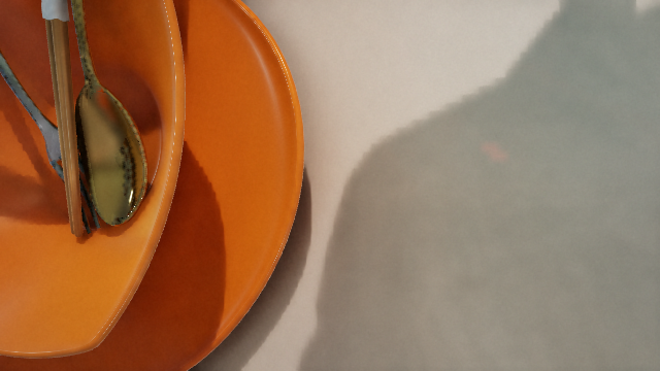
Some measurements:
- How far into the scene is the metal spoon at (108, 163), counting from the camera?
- ~24 cm
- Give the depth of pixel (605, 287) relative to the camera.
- ~18 cm
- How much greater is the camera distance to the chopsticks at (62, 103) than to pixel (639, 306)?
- ~5 cm
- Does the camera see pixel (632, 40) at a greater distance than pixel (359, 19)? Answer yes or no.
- no
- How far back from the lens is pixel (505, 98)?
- ~20 cm
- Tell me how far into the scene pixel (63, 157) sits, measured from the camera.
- ~24 cm
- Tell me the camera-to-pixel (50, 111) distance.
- ~28 cm
